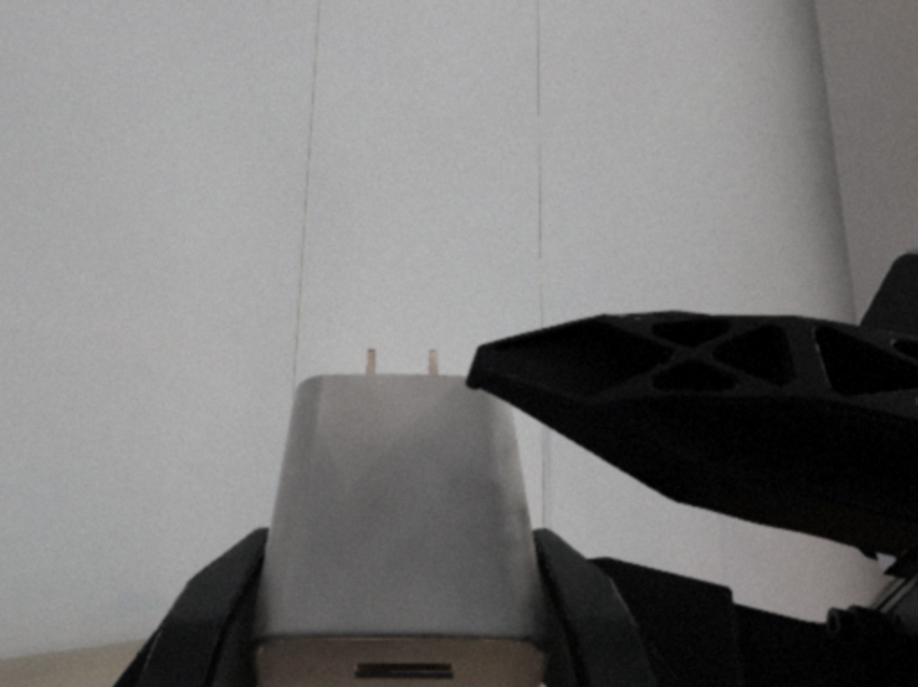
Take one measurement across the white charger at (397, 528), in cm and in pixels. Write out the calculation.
Physical span ≈ 3.8 cm
Edges: (269, 528), (532, 528)
Apparent span = 532 − 269 = 263 px
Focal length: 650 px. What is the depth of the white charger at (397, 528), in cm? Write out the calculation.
Depth = focal length × physical span ÷ apparent span = 650 × 3.8 ÷ 263 = 9.4 cm
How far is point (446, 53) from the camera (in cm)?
104.8
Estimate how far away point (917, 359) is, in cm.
7.8
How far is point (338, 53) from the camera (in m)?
0.940
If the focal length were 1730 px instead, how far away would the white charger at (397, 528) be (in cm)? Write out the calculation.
Depth = focal length × physical span ÷ apparent span = 1730 × 3.8 ÷ 263 = 25.0 cm
